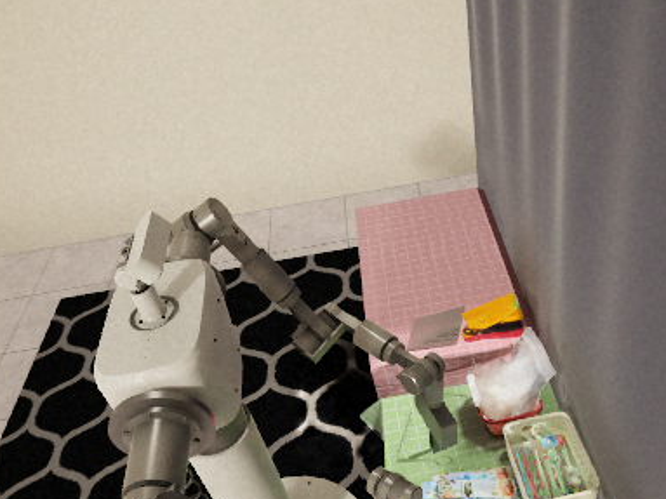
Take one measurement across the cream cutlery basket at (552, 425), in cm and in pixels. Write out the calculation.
Physical size ~ 20.2 cm
Edges: (516, 478), (587, 454)
Apparent size = sqrt((587 - 516)**2 + (478 - 454)**2) = 75 px
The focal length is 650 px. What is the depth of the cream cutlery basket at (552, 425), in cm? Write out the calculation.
Distance = focal length * physical size / apparent size = 650 * 20.2 / 75 = 175.1 cm
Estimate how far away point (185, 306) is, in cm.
119.5
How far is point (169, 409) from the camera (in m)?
1.080
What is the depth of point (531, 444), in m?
1.847
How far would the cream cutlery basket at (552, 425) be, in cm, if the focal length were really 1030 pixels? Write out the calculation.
Distance = focal length * physical size / apparent size = 1030 * 20.2 / 75 = 277.4 cm
